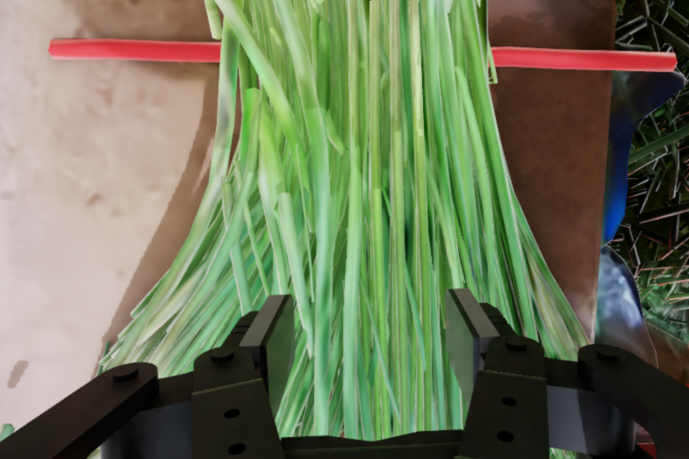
[INFO] sideways and up-down TCP shift to the red tie strip located at (553, 57) (centimeters; positive means right and down): (11, -10)
[INFO] sideways and up-down TCP shift to the single green onion located at (426, 398) (centimeters; positive means right and down): (3, 7)
[INFO] sideways and up-down TCP shift to the point at (18, 3) (centimeters; count right and down as positive): (-19, -13)
[INFO] fingertip approach offset of the single green onion located at (426, 398) (centimeters): 7
[INFO] the red tie strip located at (553, 57) offset from fingertips along pointing direction (centimeters): 13
[INFO] the point at (18, 3) offset from fingertips along pointing direction (centimeters): 14
